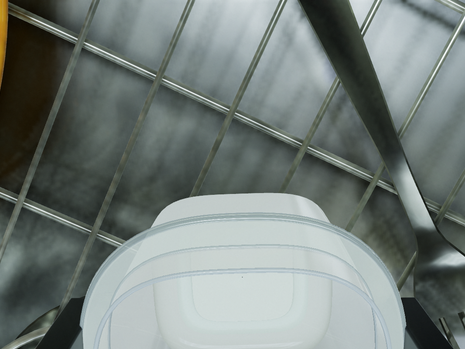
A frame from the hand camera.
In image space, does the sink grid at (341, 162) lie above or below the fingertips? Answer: above
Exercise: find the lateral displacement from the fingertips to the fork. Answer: 6.8 cm to the right
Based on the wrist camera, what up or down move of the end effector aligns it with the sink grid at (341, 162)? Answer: 3.2 cm up
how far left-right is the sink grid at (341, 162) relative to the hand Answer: 3.4 cm to the right
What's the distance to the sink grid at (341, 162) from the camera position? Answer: 19.4 cm
